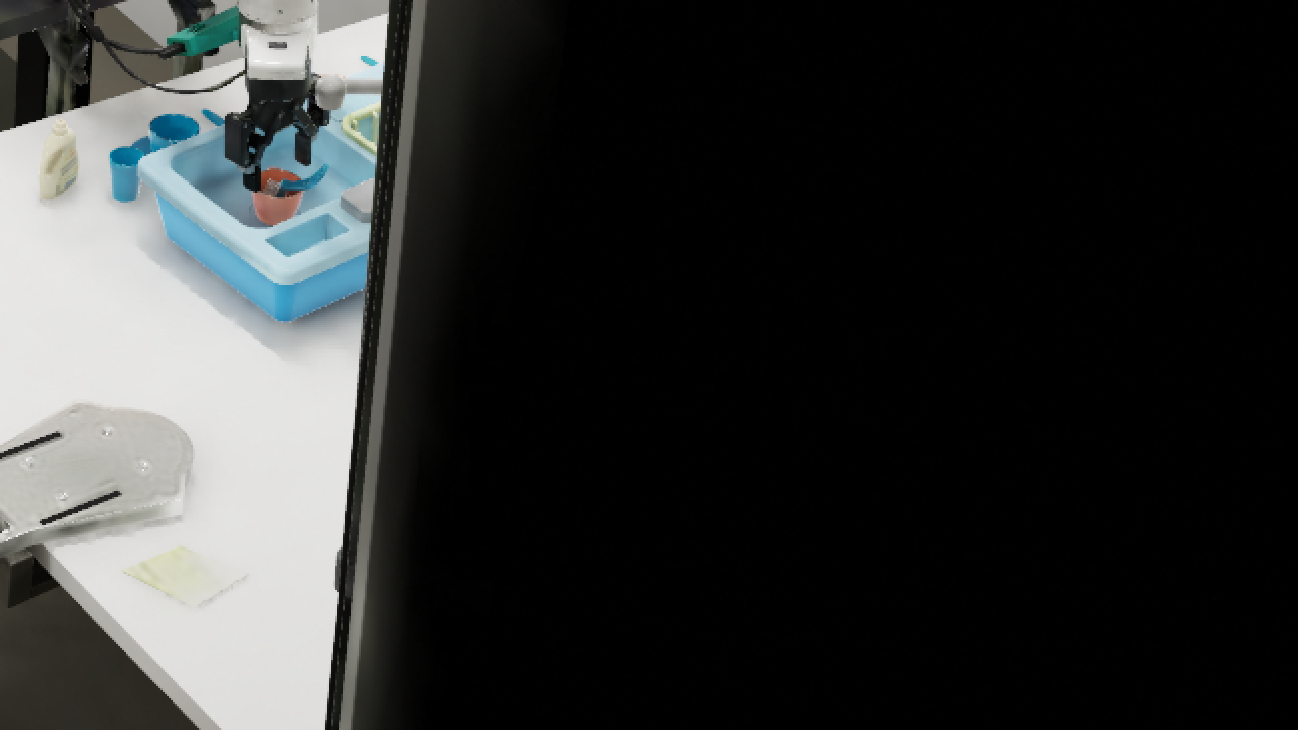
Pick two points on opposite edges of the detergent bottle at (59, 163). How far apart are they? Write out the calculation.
Actual size ≈ 8.7 cm
Edges: (54, 198), (66, 126)
Apparent size = √((66 - 54)² + (198 - 126)²) = 73 px
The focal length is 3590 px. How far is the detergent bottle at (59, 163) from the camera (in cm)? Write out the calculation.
Depth = focal length · actual size / apparent size = 3590 · 8.7 / 73 = 427.8 cm
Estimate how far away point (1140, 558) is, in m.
3.48
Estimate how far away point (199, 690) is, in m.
3.46
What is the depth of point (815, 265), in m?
2.89
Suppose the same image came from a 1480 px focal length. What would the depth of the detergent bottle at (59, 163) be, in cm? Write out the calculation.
Depth = focal length · actual size / apparent size = 1480 · 8.7 / 73 = 176.4 cm
